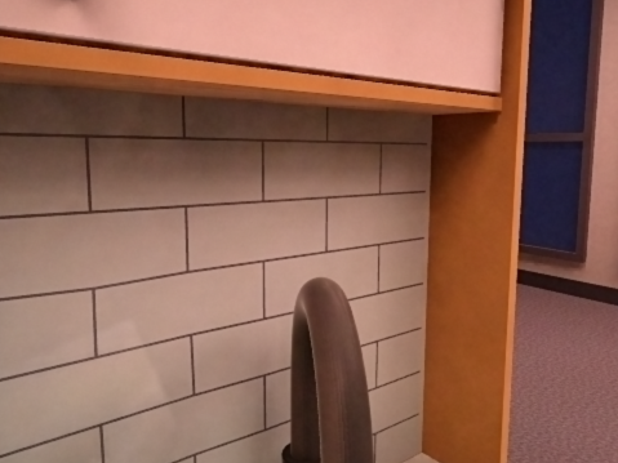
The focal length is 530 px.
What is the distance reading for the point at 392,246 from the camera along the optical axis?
39.8 centimetres

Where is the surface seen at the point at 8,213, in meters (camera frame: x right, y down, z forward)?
(-0.136, -0.008, 0.249)

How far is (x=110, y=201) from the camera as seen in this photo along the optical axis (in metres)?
0.274

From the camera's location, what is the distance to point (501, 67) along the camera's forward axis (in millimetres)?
353

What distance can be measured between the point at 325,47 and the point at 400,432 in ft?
1.028

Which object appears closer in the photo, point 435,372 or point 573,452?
point 435,372

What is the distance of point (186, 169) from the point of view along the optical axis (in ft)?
0.968

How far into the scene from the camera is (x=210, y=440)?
0.326 meters

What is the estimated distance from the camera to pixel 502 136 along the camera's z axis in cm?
35.7

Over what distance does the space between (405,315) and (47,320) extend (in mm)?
255

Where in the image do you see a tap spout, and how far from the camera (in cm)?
[330, 363], 21.4 cm

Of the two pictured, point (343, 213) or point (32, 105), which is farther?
point (343, 213)

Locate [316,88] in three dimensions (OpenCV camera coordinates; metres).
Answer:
(0.004, -0.072, 0.263)

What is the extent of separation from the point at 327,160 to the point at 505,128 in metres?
0.126

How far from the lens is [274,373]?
0.347m

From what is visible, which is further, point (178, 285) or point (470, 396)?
point (470, 396)

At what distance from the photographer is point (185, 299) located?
11.99 inches

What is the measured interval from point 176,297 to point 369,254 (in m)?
0.146
